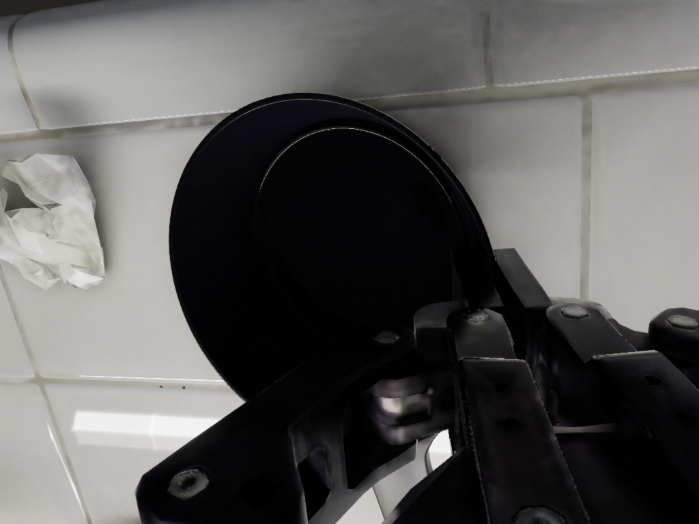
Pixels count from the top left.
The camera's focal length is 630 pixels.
- From the spot at [71, 1], how far is the spot at [237, 152]?
A) 2658mm
B) 1232mm
C) 5733mm
- B)
- Compute the norm of the vector from the spot at [470, 366] to the spot at [253, 138].
A) 45mm
B) 97mm
C) 210mm
- B)
- Say whether the spot at [253, 138] sits closer to the lens than the spot at [71, 1] does.
A) Yes
B) No
- A)
- i need the depth for the spot at [470, 366]
A) 213mm
B) 459mm
C) 99mm
- C)
- In three-dimensional space, how far apart are the spot at [484, 471] and the spot at [594, 494] (millimeters)?
- 16mm
- How far from the camera would you say the spot at [237, 152] is?
A) 1222mm
B) 170mm
C) 328mm
D) 633mm
- B)
- the depth at the spot at [146, 504]?
A) 81mm
B) 125mm
C) 193mm
- A)
- Range to the spot at [484, 471]?
A) 134mm
B) 44mm
C) 77mm
D) 234mm
- C)
